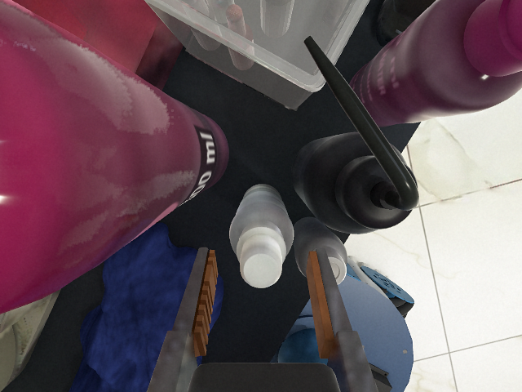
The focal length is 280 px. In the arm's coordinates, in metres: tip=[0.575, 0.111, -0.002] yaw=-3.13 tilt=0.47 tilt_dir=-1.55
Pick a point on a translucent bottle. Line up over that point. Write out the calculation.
Translucent bottle: at (260, 197)
Spot straight below the gripper: (262, 258)
Gap right in the image ≈ -0.002 m
Gap up in the image ≈ 0.021 m
Image right, in the arm's axes = (cos(yaw), sin(yaw)) = (cos(-3.13), sin(-3.13)) = (-1.000, -0.012)
Image up, in the arm's axes = (-sin(yaw), cos(yaw)) = (0.012, -1.000)
Move = gap right × image right + gap up × image up = -0.002 × (-1.000, -0.012) + 0.021 × (0.012, -1.000) = (0.002, -0.021) m
New position = tip + move = (0.575, 0.111) + (0.002, -0.021) = (0.577, 0.090) m
Length of the move = √(0.002² + (-0.021)²) = 0.021 m
Lined up already (within 0.02 m)? 0.021 ≥ 0.02, so no
